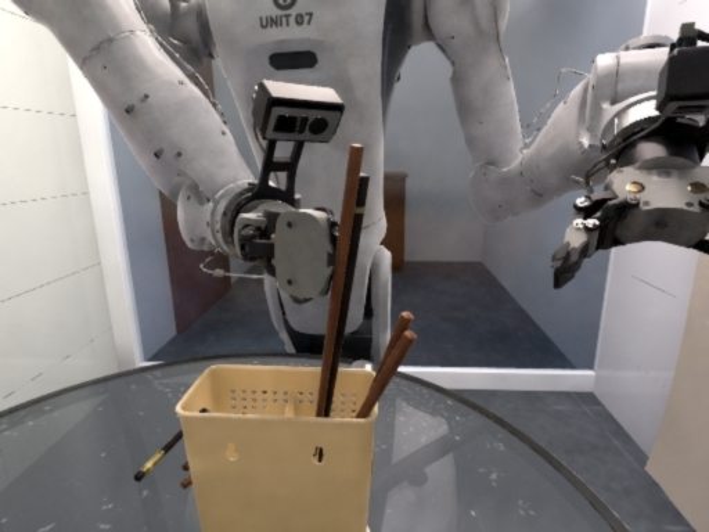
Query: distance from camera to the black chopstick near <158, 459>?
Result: Around 48.0 centimeters.
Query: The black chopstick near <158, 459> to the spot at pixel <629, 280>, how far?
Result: Around 173.7 centimeters.
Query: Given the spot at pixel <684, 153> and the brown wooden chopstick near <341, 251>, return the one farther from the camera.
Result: The spot at pixel <684, 153>.
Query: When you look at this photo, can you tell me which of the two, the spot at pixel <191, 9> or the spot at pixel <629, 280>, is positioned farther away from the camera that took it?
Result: The spot at pixel <629, 280>.
